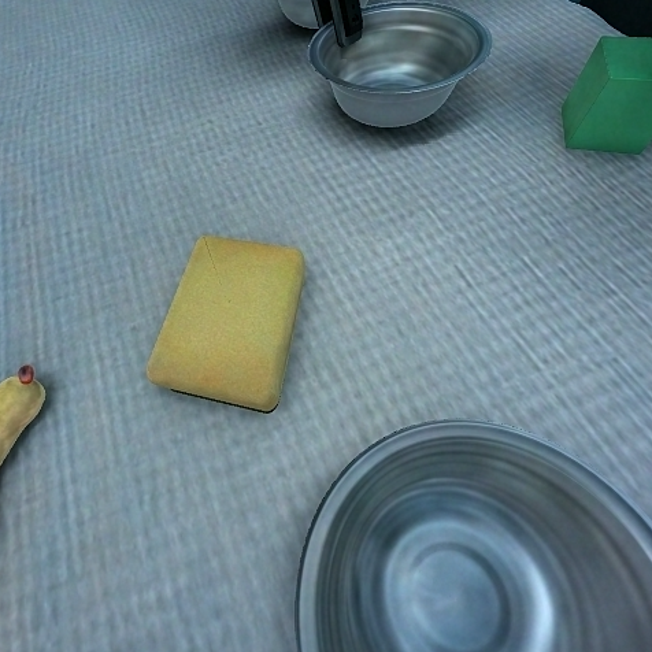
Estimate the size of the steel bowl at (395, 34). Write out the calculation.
Actual span ≈ 12.2 cm
Opposite edges: (337, 98), (462, 10)
Apparent span = √((462 - 337)² + (98 - 10)²) = 153 px
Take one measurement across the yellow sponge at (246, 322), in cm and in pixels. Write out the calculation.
Actual span ≈ 7.0 cm
Opposite edges: (171, 305), (292, 333)
Apparent span = √((292 - 171)² + (333 - 305)²) = 124 px
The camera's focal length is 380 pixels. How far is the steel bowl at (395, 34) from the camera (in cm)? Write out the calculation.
Depth = focal length · actual span / apparent span = 380 · 12.2 / 153 = 30.3 cm
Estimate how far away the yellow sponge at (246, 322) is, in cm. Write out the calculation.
Depth = focal length · actual span / apparent span = 380 · 7.0 / 124 = 21.5 cm
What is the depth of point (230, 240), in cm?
23.2
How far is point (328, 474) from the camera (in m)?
0.192
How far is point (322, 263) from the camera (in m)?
0.254
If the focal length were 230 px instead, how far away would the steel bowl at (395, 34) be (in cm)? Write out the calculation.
Depth = focal length · actual span / apparent span = 230 · 12.2 / 153 = 18.3 cm
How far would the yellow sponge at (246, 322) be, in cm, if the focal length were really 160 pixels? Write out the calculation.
Depth = focal length · actual span / apparent span = 160 · 7.0 / 124 = 9.0 cm
